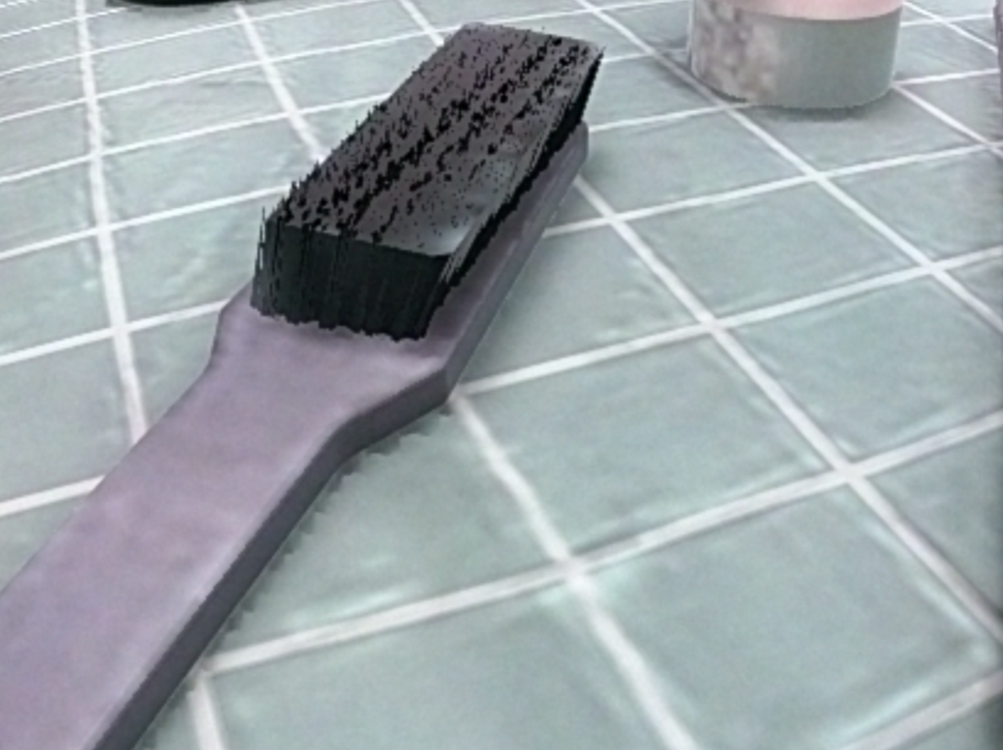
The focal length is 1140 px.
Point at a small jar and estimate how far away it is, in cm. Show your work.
Position in the image: (714, 55)
Edges: (689, 41), (894, 61)
Size in the image = √((894 − 689)² + (61 − 41)²) = 206 px
Actual size ≈ 4.9 cm
Distance = focal length × actual size / size in the image = 1140 × 4.9 / 206 = 27.1 cm
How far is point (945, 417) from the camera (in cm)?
16.0
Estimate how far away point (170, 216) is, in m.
0.22
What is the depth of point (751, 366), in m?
0.17
